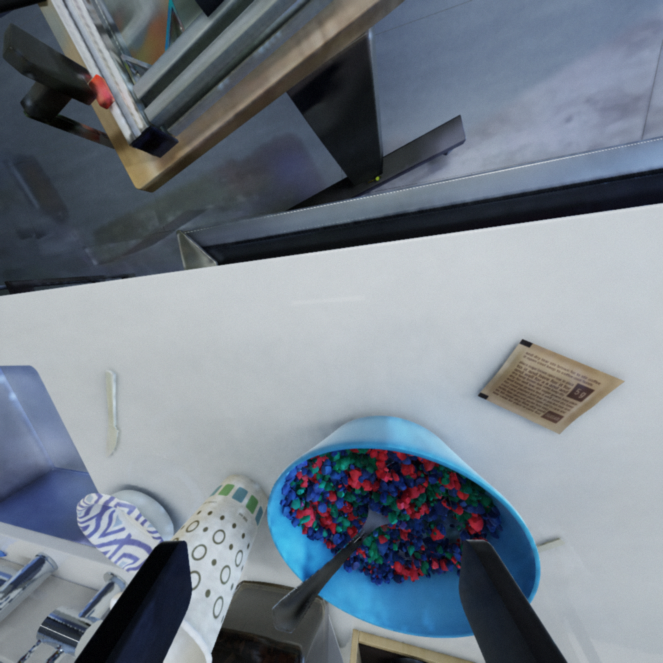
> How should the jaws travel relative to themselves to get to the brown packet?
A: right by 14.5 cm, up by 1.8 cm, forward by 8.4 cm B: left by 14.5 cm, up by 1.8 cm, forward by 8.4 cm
A
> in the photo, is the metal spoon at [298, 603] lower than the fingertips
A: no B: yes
B
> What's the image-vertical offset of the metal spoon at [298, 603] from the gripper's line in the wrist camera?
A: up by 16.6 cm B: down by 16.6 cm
B
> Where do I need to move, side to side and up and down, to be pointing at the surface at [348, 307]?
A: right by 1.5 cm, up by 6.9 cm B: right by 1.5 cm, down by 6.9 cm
A
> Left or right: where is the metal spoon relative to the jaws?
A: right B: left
B
